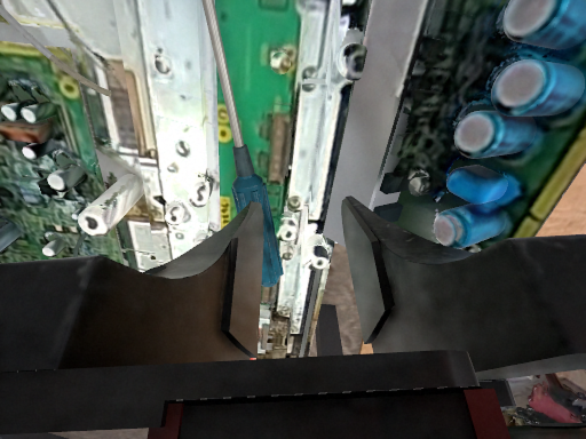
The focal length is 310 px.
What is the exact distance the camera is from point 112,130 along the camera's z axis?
0.187 metres

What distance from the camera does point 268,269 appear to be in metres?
0.211

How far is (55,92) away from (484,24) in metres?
0.206

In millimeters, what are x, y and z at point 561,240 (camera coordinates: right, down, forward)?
(29, 2, 33)

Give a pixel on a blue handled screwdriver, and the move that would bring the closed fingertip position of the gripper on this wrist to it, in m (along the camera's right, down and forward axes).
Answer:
(248, 186), offset (-0.029, -0.009, 0.037)

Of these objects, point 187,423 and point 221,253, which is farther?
point 221,253

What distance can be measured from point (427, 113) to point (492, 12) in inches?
1.67

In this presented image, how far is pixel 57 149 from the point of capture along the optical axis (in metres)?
0.178

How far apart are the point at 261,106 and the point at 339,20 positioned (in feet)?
0.182

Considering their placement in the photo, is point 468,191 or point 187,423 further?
point 468,191

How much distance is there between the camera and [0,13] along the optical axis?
0.432 ft

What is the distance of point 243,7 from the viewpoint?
143 millimetres

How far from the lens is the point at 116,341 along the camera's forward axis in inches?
1.50

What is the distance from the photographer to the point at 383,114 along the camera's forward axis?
0.132m

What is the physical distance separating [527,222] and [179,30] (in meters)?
0.181

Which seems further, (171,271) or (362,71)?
(362,71)

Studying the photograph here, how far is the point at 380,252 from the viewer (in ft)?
0.288

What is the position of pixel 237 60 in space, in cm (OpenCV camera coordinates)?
(-2.8, -8.0, 15.5)
